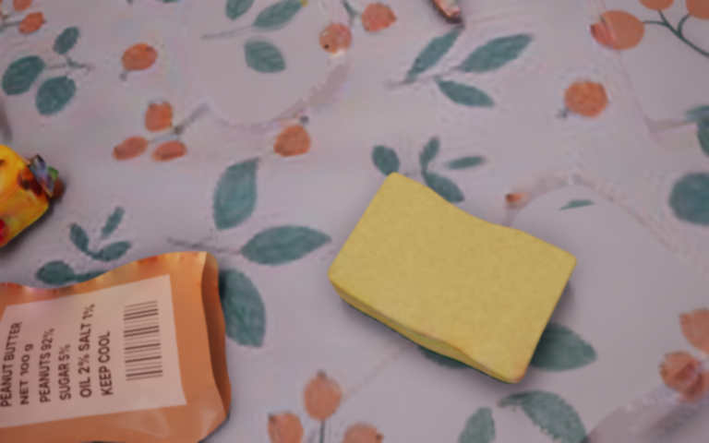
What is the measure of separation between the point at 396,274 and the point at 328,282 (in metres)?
0.051

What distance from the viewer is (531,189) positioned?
0.299 meters

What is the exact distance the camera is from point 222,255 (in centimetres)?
31.9

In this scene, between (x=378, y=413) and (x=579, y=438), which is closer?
(x=579, y=438)

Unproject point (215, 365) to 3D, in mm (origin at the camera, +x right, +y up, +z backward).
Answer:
(-71, -74, -291)

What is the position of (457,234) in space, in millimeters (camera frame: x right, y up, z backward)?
(48, -6, -264)

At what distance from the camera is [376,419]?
10.60 inches

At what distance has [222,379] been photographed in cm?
28.9

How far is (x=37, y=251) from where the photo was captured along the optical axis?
345mm

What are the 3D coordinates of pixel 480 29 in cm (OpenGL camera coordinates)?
(7.6, 11.6, -34.4)

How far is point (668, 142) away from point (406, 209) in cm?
14.4

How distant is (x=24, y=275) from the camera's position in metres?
0.340

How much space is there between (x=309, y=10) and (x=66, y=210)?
0.202m

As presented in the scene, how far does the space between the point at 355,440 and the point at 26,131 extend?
302 mm

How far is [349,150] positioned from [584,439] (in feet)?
0.623

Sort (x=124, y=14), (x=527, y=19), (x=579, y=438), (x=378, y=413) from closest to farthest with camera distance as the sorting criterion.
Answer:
(x=579, y=438), (x=378, y=413), (x=527, y=19), (x=124, y=14)

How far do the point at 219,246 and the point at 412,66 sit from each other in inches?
6.18

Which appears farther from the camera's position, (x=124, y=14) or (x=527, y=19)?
(x=124, y=14)

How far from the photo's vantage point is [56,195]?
0.359 m

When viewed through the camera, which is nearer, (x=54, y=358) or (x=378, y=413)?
(x=378, y=413)

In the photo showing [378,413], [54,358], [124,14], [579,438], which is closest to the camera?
[579,438]

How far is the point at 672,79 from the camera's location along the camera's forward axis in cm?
30.7

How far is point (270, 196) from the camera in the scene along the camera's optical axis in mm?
328
